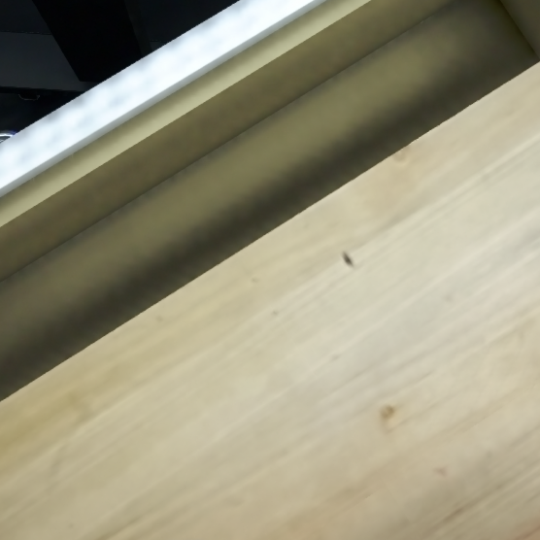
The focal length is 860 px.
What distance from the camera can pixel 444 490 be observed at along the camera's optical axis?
33.7 centimetres

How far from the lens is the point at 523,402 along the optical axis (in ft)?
1.12

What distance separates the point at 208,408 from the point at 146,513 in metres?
0.05

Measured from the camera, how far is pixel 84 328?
49.7 cm

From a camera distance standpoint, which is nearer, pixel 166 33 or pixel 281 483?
pixel 281 483

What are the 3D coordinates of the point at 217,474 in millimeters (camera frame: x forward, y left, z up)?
(335, 21, -80)

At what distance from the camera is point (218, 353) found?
0.34 m

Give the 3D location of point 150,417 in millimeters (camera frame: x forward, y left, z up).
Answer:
(336, 47, -58)

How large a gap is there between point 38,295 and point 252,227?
131 millimetres

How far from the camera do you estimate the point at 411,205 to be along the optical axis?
1.145 ft

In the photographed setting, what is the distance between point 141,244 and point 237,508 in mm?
211

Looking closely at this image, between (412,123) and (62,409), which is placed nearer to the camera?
(62,409)

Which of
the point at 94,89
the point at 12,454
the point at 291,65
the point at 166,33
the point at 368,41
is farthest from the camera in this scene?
the point at 166,33

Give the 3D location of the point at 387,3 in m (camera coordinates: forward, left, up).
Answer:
(0.442, -0.060, 0.137)

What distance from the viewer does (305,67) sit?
463 mm

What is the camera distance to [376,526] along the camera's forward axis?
33.5 centimetres

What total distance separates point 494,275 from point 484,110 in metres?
0.07

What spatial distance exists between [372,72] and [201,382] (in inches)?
10.25

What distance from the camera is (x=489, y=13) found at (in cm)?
52.7

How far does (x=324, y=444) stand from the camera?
0.34 meters

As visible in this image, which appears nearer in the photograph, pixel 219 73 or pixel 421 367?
pixel 421 367

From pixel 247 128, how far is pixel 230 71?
0.320ft

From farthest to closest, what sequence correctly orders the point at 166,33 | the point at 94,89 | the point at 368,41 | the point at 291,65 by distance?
the point at 166,33 → the point at 368,41 → the point at 291,65 → the point at 94,89
